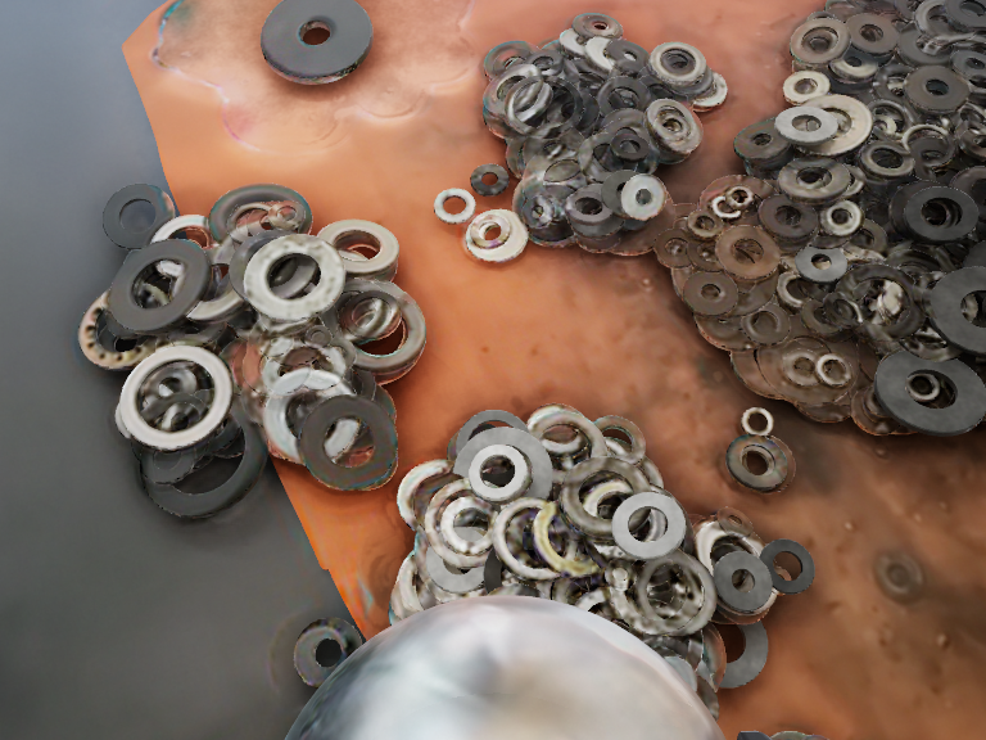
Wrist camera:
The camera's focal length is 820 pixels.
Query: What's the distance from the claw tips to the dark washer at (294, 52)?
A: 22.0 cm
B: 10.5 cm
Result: A
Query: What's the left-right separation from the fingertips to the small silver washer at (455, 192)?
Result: 2.0 cm to the left.
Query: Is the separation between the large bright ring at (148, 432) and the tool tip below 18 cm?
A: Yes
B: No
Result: A
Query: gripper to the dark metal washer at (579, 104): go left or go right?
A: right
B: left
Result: A
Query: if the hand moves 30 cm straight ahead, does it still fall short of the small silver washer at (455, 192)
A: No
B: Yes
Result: A
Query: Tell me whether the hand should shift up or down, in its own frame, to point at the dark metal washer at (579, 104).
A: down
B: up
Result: B
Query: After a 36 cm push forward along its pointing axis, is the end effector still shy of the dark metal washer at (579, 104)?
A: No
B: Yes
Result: A
